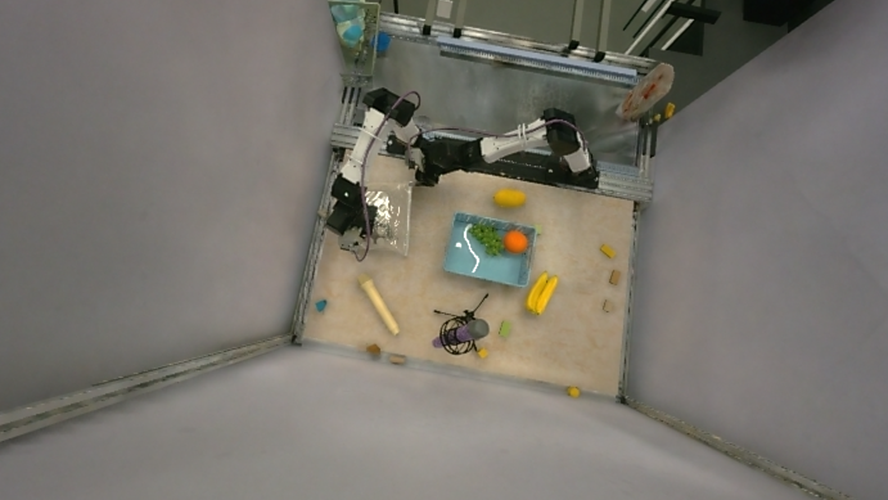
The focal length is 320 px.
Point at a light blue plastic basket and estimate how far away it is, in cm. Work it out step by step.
Position in the image: (476, 265)
Opposite edges: (447, 240), (534, 258)
Apparent size = √((534 - 447)² + (258 - 240)²) = 89 px
Physical size ≈ 30.8 cm
Depth = focal length · physical size / apparent size = 320 · 30.8 / 89 = 110.7 cm
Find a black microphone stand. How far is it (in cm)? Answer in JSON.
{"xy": [472, 318], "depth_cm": 93.2}
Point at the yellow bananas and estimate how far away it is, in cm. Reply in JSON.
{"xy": [536, 303], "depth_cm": 110.4}
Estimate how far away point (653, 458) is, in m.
0.646
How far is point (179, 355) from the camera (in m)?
0.611
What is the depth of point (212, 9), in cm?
54.2
